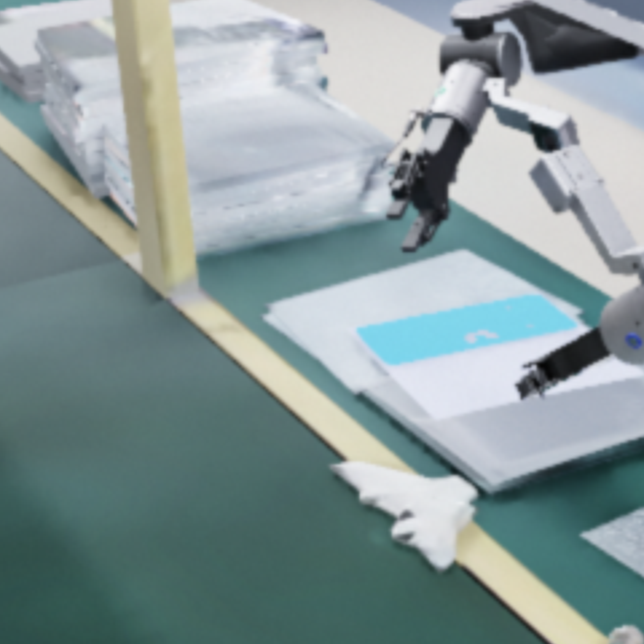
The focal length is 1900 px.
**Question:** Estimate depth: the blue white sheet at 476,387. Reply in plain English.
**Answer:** Maybe 1.73 meters.

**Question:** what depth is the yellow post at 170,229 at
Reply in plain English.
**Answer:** Around 1.99 meters.

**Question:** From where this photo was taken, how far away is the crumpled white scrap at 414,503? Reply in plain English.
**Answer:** Depth: 1.58 meters.

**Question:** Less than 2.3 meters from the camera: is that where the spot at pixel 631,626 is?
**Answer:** yes

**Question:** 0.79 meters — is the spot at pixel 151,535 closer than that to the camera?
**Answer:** no

